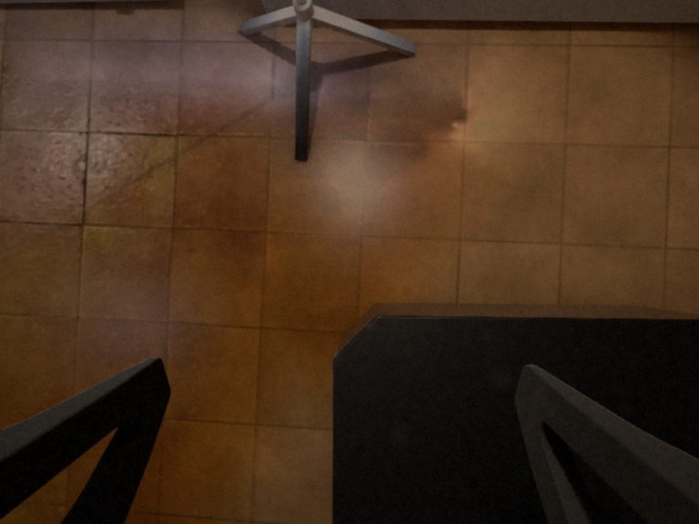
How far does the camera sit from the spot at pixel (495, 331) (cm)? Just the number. 53.4
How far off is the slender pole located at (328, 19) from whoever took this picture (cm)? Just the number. 64.5
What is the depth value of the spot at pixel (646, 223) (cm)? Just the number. 75.7
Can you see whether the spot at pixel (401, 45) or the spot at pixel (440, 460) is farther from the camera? spot at pixel (401, 45)
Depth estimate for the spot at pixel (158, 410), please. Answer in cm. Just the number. 10.6
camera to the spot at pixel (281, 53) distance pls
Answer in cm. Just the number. 80.5
